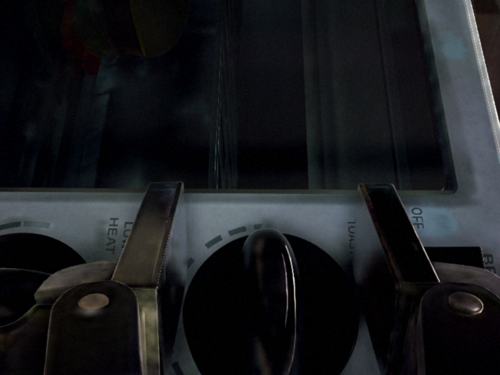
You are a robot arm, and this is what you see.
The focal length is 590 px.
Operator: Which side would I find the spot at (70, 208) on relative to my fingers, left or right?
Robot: left
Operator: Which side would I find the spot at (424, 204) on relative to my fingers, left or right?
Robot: right
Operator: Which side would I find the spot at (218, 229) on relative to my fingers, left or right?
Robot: left
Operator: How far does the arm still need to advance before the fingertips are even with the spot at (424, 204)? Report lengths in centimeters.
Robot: 1.0cm
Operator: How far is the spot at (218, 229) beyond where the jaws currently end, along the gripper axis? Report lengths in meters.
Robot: 0.005m
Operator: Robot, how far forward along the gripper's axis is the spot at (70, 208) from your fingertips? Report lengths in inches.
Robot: 0.4in
